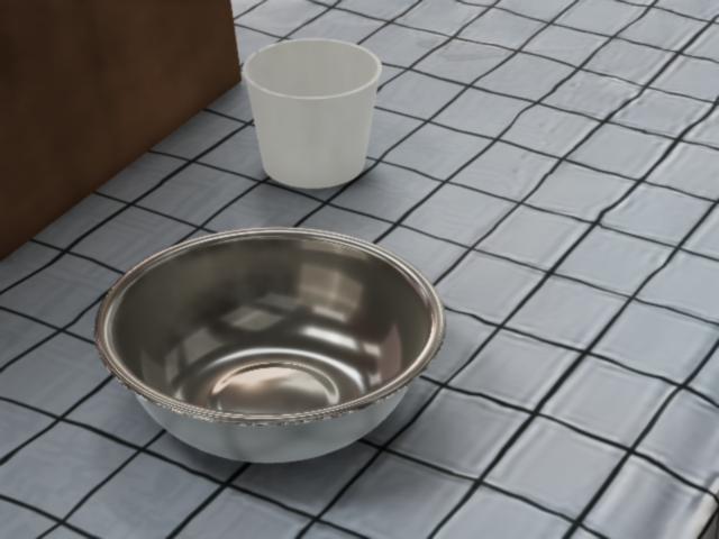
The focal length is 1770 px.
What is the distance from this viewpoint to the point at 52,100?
0.780 meters

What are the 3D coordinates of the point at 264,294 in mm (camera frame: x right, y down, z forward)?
(-38, 10, 714)

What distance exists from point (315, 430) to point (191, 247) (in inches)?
4.55

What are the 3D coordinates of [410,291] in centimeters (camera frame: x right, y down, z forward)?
(2.0, 0.8, 68.0)

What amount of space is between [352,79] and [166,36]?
92 millimetres

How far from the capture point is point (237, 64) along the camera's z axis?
909 millimetres

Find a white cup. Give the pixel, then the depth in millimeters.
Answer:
[308, 128], 796 millimeters

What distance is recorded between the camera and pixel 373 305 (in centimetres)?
70.0

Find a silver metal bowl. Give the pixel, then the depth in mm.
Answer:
(192,320), 703 mm

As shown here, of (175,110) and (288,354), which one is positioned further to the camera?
(175,110)

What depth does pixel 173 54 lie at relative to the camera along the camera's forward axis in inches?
33.72

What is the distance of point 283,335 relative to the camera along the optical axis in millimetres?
711

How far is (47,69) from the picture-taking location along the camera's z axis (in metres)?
0.773

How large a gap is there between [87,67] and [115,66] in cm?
2.1

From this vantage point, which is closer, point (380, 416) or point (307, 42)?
point (380, 416)

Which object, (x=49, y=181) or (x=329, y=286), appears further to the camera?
(x=49, y=181)

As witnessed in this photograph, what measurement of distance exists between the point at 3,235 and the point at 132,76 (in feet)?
0.361

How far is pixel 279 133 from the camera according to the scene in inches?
31.61

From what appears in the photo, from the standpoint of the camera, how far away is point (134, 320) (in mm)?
679
